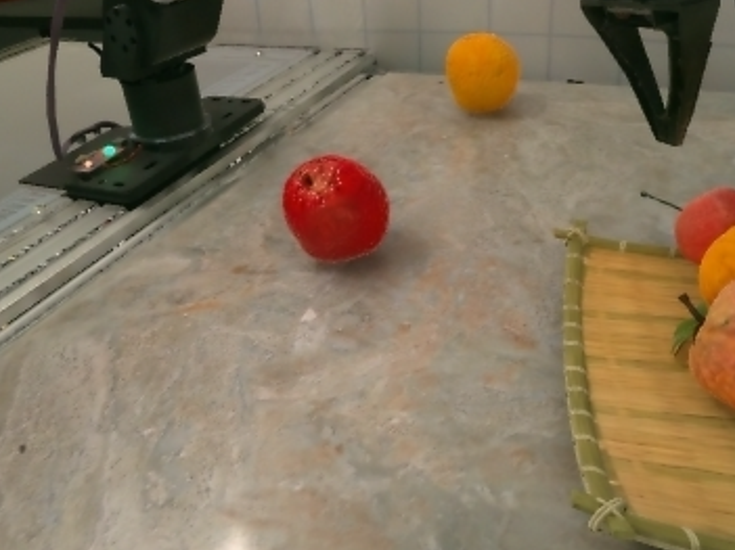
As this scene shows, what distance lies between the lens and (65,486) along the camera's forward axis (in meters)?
0.328

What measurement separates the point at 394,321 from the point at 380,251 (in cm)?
7.6

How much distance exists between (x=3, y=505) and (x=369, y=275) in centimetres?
23.1

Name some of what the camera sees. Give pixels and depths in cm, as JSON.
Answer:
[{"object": "dark red fruit", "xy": [340, 216], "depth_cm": 42.9}, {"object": "orange fruit", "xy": [497, 63], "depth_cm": 63.1}]

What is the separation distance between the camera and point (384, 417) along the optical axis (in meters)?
0.352

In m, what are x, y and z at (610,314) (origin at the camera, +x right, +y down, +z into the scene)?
(0.122, 0.020, 0.387)

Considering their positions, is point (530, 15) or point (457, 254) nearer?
point (457, 254)

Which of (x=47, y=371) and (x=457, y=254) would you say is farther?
(x=457, y=254)

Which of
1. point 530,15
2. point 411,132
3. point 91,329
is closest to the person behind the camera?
point 91,329

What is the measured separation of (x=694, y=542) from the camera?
257 mm

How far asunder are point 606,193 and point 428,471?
28.0 cm

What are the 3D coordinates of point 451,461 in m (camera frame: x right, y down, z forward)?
(0.035, 0.079, 0.327)

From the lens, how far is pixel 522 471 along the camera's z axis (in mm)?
320

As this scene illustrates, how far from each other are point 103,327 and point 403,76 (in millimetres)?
464

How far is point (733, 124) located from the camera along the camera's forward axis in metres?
0.604

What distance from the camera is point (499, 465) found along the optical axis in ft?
1.061

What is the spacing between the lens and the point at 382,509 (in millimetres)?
308

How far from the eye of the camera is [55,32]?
1.674 feet
